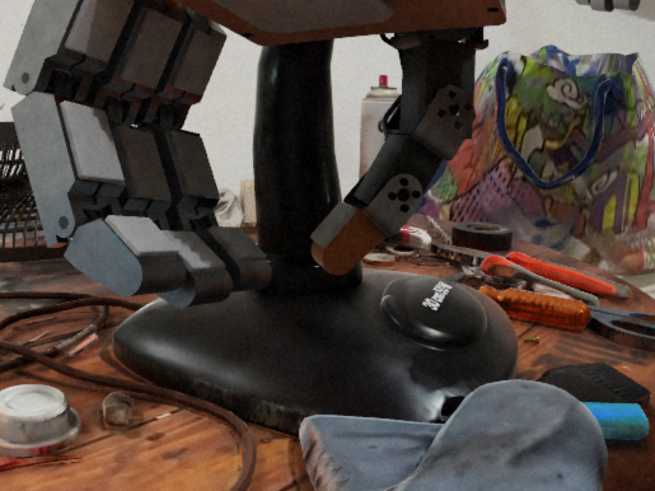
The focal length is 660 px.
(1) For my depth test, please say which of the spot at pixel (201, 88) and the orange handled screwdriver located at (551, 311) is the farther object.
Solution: The more distant is the orange handled screwdriver located at (551, 311).
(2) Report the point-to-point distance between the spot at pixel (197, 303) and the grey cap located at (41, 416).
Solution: Looks like 3.4 inches.
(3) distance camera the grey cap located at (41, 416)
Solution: It's about 10.1 inches away.
